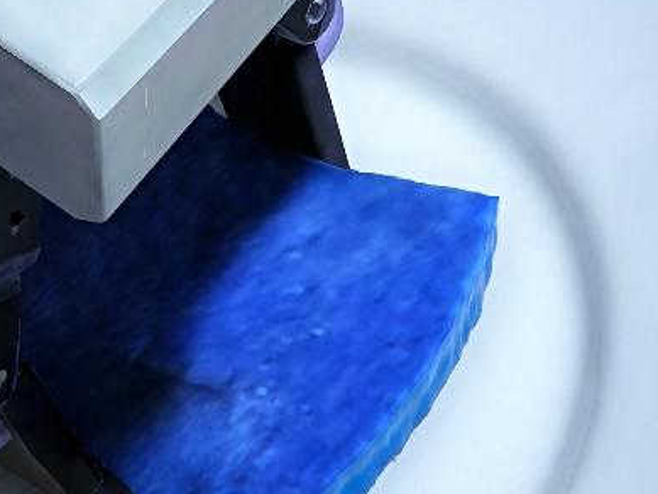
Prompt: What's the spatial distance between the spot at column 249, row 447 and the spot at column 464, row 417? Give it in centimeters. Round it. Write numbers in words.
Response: Four centimetres

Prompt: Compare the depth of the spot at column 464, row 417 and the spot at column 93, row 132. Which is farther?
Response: The spot at column 464, row 417

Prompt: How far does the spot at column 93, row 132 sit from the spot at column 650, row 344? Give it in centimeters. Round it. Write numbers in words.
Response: Nineteen centimetres

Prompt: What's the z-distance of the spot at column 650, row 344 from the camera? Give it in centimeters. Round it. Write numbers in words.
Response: Twenty-eight centimetres

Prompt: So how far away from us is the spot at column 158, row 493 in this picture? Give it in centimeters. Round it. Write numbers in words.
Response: Twenty-eight centimetres

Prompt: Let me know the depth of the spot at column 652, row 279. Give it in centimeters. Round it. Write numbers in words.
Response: Twenty-nine centimetres

